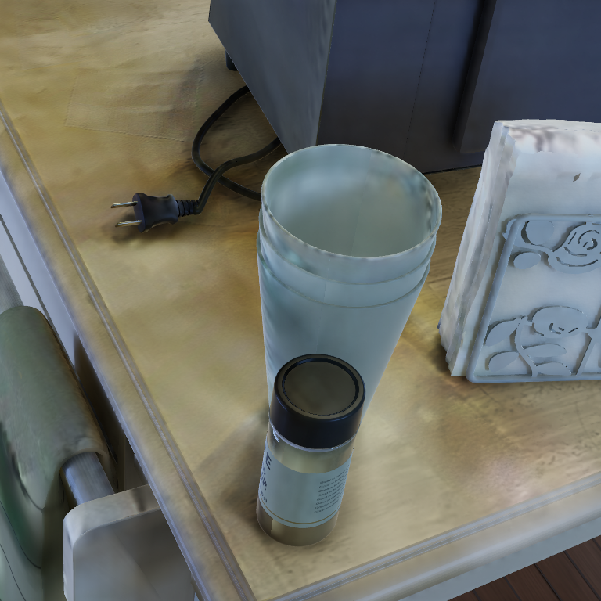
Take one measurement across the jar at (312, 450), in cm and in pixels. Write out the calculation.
Physical size ~ 4.3 cm
Edge pixels: (265, 442), (351, 458)
Apparent size = sqrt((351 - 265)**2 + (458 - 442)**2) = 87 px
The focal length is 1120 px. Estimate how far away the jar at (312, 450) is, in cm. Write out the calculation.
Depth = focal length * physical size / apparent size = 1120 * 4.3 / 87 = 55.4 cm
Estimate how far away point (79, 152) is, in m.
0.799
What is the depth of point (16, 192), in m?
0.768
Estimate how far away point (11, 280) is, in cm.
82.5
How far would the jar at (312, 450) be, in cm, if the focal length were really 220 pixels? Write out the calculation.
Depth = focal length * physical size / apparent size = 220 * 4.3 / 87 = 10.9 cm
